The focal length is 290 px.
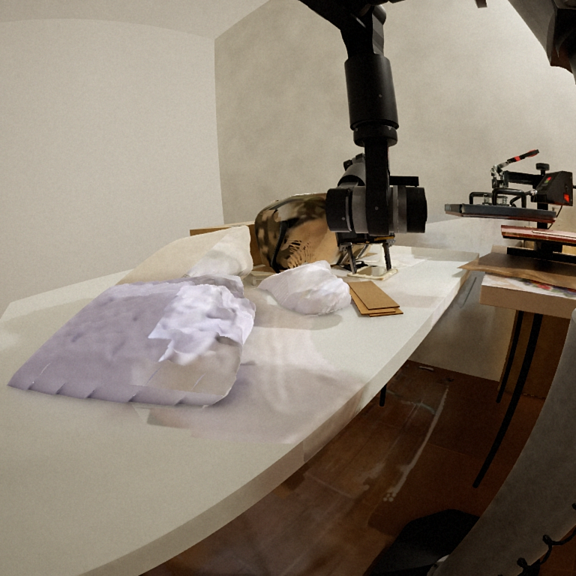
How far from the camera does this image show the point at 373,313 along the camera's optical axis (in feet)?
1.606

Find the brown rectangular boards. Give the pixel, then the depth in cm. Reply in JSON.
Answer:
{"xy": [368, 291], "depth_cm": 60.2}

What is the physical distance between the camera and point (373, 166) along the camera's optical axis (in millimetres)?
397

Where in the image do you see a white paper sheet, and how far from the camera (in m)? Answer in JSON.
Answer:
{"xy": [413, 259], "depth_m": 0.939}

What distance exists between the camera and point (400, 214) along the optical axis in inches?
15.28

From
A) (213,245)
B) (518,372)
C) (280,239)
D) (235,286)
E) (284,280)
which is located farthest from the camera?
(518,372)

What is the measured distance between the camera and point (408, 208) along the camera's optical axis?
15.02 inches

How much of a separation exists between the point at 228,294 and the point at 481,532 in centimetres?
65.3

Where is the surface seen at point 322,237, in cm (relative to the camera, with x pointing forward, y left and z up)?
(80.0, -9.9, 14.4)

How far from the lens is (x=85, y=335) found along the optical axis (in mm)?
340

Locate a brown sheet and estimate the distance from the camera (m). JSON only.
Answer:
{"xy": [500, 266], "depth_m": 0.677}

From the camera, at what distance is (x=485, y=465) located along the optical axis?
0.689 m

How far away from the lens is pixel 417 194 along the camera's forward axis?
1.239 ft

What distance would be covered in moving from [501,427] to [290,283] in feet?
2.628

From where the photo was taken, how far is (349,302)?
546mm

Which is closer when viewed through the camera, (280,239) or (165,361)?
(165,361)

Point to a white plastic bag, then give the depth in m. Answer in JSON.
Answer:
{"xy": [291, 289], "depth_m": 0.588}

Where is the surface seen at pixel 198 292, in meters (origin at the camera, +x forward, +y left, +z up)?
(0.432, 0.140, -0.008)

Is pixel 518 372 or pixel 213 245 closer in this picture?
pixel 213 245

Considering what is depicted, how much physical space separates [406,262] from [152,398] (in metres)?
0.852

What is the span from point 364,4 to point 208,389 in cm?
60.4

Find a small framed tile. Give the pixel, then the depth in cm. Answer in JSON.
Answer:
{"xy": [381, 275], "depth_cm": 73.6}
